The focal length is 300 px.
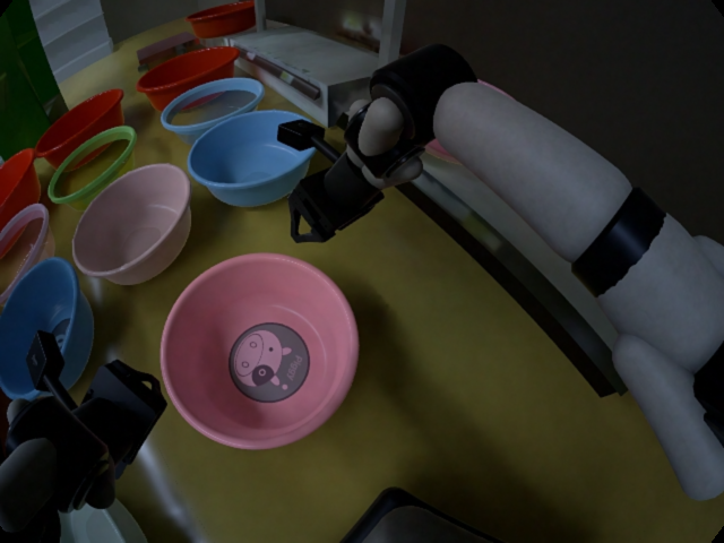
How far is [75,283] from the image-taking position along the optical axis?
1.422 ft

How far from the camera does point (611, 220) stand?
10.6 centimetres

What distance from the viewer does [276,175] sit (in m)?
0.618

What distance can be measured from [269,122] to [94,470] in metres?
0.905

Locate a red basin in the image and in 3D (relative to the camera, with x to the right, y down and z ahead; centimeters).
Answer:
(243, 18), at (-66.6, -142.5, 120.9)

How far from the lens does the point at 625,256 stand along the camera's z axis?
10.1 centimetres

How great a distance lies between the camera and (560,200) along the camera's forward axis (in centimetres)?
12.2

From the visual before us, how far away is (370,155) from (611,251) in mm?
183

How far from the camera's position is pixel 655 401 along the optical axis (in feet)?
0.279

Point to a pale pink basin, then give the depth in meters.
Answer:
(115,232), 0.646 meters

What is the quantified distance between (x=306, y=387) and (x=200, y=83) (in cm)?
117.9

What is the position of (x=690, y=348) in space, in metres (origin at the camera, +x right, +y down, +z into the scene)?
(0.151, 0.036, 0.077)

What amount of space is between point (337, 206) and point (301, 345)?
323 mm

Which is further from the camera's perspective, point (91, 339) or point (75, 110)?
point (75, 110)

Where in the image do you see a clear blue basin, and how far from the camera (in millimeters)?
(200, 108), 946 millimeters

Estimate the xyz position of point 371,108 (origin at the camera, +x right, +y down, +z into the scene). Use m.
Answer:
(0.006, -0.108, 0.181)

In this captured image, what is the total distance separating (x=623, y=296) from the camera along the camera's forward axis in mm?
105

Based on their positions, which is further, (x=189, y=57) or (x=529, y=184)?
(x=189, y=57)

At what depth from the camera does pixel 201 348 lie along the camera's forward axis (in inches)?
19.81

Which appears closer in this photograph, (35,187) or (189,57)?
(35,187)
